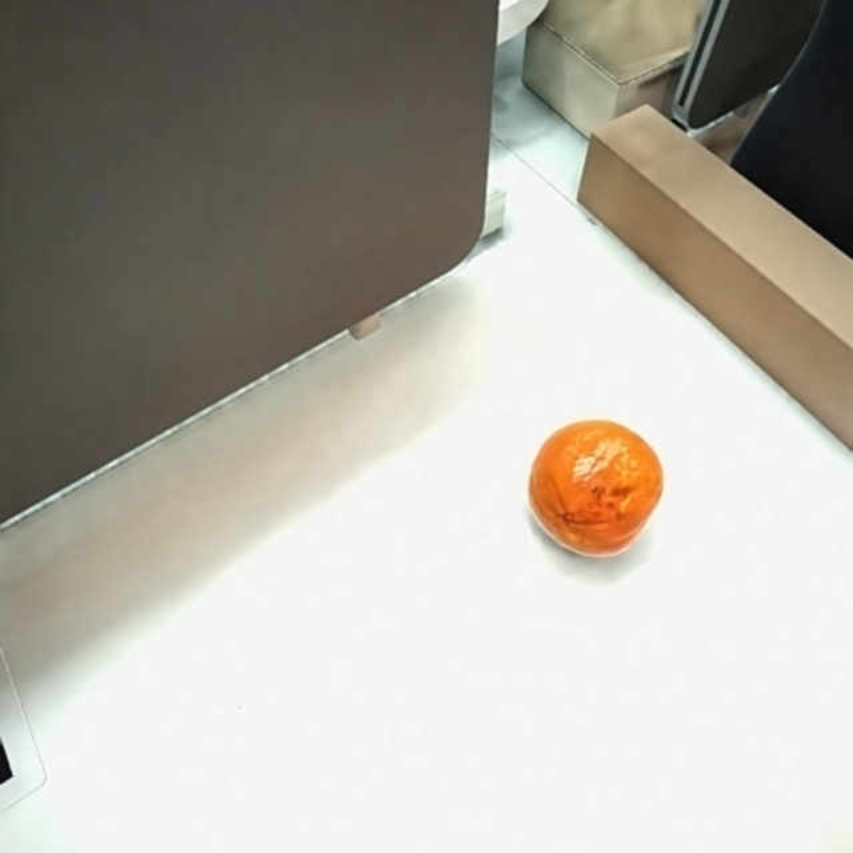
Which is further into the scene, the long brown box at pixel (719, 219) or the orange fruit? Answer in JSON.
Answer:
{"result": "long brown box"}
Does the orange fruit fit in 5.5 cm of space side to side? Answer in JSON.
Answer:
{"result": false}
